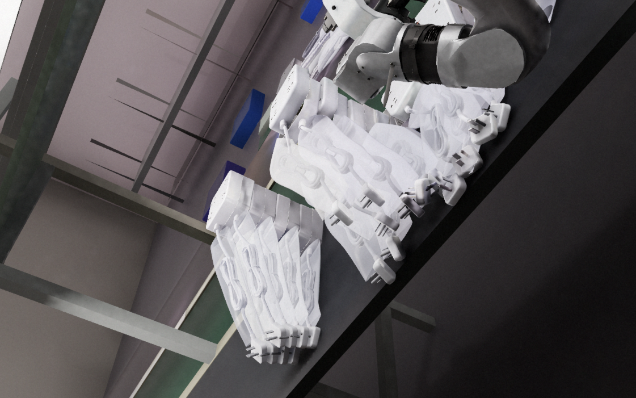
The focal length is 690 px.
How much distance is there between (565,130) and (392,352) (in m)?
0.856

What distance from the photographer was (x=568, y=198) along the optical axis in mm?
1960

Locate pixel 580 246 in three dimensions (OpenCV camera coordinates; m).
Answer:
(0.690, 0.124, 1.832)

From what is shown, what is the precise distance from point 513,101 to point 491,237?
4.502ft

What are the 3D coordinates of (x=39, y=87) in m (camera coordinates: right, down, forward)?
(-0.540, -0.217, 1.337)

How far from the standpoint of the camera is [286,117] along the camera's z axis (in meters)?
1.173

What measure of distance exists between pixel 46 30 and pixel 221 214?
0.942m

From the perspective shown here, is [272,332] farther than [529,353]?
No

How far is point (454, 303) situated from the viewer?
2.269 metres

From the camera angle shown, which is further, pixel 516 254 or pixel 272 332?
pixel 516 254

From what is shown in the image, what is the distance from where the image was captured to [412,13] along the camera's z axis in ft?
4.825

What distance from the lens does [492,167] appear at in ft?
2.973

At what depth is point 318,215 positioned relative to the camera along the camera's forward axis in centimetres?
142.2

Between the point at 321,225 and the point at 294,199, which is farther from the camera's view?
the point at 294,199

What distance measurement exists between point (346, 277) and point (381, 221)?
0.761 feet

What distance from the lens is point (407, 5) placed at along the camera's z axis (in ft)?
5.008

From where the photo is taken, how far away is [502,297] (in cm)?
204.4

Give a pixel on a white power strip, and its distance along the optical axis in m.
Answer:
[420,115], 1.032 m
